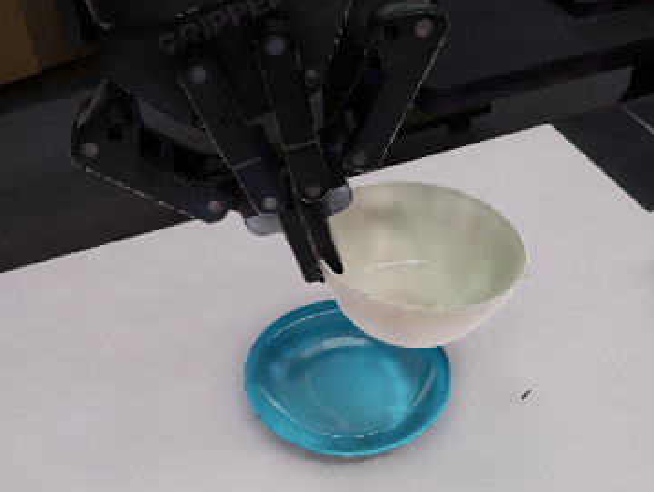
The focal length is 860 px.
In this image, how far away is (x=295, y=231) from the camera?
31.0cm

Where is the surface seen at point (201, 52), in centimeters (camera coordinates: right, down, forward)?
(-3.8, -5.9, 25.9)

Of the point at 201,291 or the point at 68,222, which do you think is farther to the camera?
the point at 68,222

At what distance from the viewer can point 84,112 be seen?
0.282 meters

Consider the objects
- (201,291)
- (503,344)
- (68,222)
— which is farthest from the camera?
(68,222)

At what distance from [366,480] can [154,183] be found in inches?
6.92

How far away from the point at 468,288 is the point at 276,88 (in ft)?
0.445

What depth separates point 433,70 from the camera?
24.65 inches

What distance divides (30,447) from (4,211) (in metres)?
1.597

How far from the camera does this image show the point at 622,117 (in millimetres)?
596

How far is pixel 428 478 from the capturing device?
0.384 meters

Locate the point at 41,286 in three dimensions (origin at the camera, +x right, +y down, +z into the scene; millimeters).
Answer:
(-172, 24, 497)

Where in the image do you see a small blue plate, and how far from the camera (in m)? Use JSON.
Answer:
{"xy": [302, 364], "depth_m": 0.435}

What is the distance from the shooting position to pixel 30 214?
1.860 m

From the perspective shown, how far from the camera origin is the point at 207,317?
0.469 metres

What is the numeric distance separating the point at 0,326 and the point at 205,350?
12.4 centimetres

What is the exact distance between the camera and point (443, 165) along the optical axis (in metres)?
0.568

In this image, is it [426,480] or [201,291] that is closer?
[426,480]
